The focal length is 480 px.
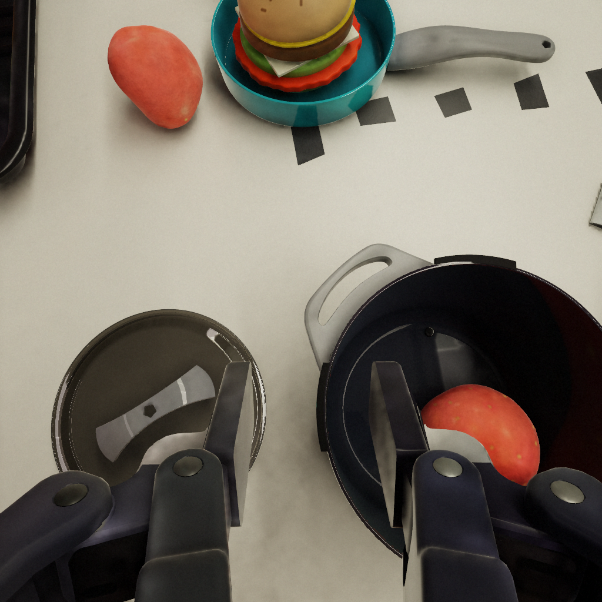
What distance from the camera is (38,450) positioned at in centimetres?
25.1

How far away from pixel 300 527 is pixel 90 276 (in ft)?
0.595

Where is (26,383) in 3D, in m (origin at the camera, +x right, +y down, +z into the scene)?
(-0.150, 0.045, 0.261)

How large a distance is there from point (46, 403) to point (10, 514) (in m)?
0.205

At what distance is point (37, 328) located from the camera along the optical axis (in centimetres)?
27.0

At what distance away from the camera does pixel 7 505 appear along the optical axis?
0.243 m

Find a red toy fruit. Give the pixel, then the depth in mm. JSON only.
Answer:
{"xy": [162, 85], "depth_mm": 270}

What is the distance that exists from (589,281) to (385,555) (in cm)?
18.8

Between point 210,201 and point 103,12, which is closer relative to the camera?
point 210,201

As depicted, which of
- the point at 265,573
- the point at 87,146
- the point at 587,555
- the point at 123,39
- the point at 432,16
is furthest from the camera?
the point at 432,16

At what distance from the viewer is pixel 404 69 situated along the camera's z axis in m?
0.304

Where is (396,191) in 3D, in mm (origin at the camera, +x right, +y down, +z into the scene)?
(58, -66, 292)

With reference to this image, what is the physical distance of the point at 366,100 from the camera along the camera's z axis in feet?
0.996

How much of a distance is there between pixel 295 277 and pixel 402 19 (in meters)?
0.203

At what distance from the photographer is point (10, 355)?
26.6cm

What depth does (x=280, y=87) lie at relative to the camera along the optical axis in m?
0.293

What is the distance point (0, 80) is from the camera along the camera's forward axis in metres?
0.318

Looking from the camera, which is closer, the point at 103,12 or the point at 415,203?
the point at 415,203
